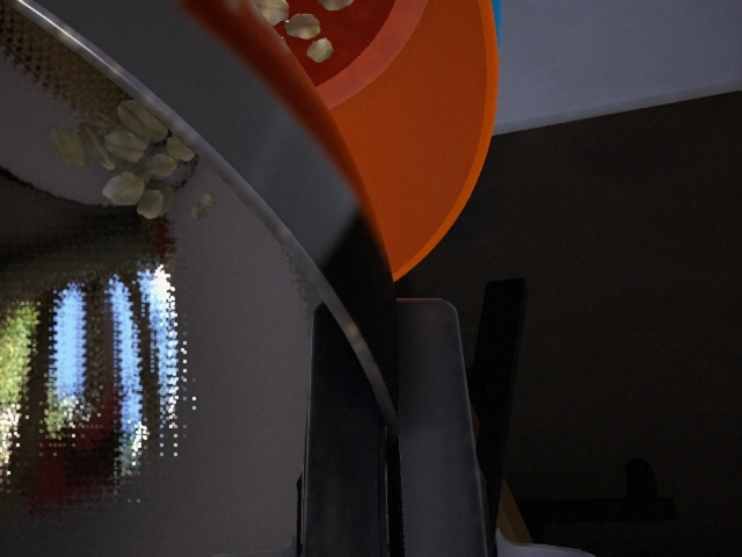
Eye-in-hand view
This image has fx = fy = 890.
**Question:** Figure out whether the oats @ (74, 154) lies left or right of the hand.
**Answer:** Measured against the claw, the oats @ (74, 154) lies left.

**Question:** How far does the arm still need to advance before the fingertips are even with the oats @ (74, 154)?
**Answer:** Measured along the approach axis, the fingertips are short of the oats @ (74, 154) by 0.052 metres.

